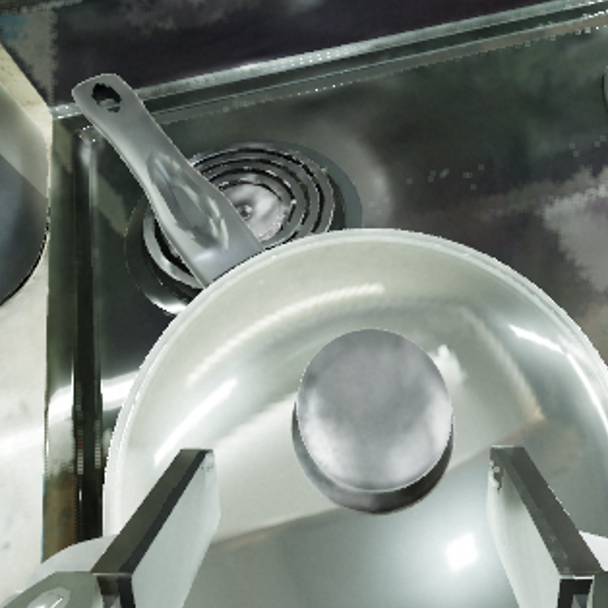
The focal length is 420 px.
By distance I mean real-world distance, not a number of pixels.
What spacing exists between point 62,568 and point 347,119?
0.39 metres

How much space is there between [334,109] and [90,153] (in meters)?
0.22

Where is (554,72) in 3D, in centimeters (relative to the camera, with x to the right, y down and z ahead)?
(25.2, -22.9, 38.0)

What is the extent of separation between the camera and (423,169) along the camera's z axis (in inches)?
13.47

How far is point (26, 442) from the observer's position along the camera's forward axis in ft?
1.10

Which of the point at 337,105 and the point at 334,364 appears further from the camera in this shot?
the point at 337,105

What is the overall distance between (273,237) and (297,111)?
0.16 m

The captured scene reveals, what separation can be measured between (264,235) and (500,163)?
20.8 centimetres

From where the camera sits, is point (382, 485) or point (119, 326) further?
point (119, 326)

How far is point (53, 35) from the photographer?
1.202 feet

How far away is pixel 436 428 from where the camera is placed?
0.349 ft

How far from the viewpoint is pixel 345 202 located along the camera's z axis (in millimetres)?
329

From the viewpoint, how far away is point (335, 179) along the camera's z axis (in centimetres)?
34.3

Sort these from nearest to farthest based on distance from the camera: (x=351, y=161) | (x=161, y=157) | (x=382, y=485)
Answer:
1. (x=382, y=485)
2. (x=161, y=157)
3. (x=351, y=161)

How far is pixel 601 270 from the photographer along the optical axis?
10.72 inches

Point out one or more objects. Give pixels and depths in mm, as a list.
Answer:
- saucepan [190,208]: 219 mm

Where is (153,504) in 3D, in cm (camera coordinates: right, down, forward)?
(-2.7, 3.8, 8.4)

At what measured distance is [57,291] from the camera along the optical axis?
1.044ft
